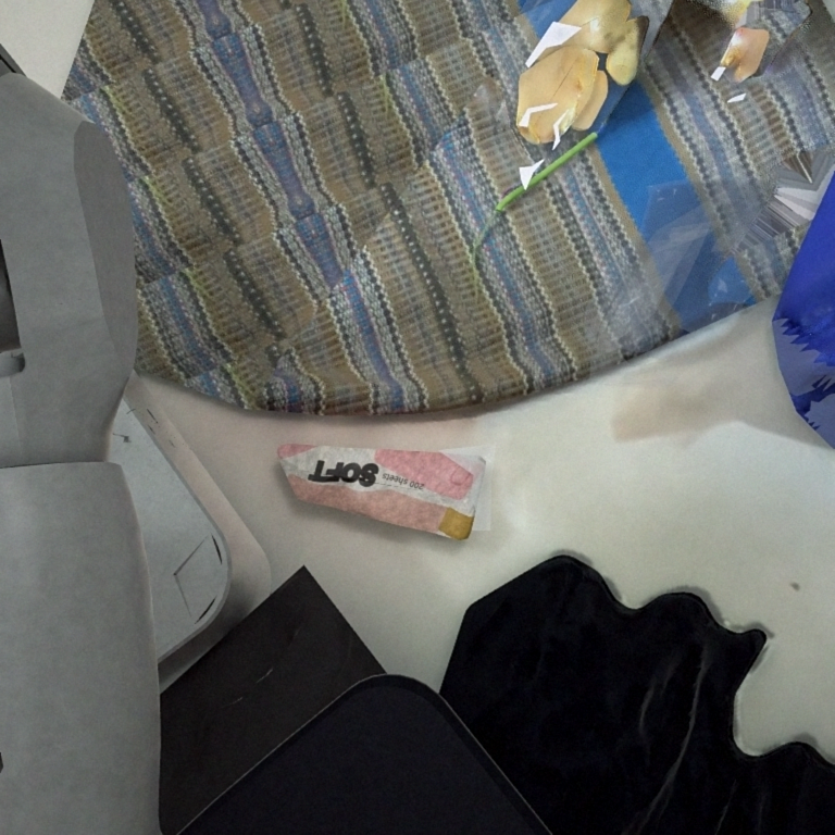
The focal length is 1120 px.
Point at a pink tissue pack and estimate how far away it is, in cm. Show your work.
Position in the image: (425, 503)
Opposite edges: (293, 491), (491, 491)
Apparent span = 491 - 293 = 198 px
Real span ~ 16.9 cm
Distance = focal length * real span / apparent span = 1120 * 16.9 / 198 = 95.6 cm
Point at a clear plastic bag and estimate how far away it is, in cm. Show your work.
Position in the image: (723, 261)
Opposite edges: (620, 251), (741, 311)
Apparent span = sqrt((741 - 620)**2 + (311 - 251)**2) = 135 px
Real span ~ 12.0 cm
Distance = focal length * real span / apparent span = 1120 * 12.0 / 135 = 99.6 cm
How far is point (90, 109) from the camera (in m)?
1.065
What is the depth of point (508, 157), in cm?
105.5
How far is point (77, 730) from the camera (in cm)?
41.8
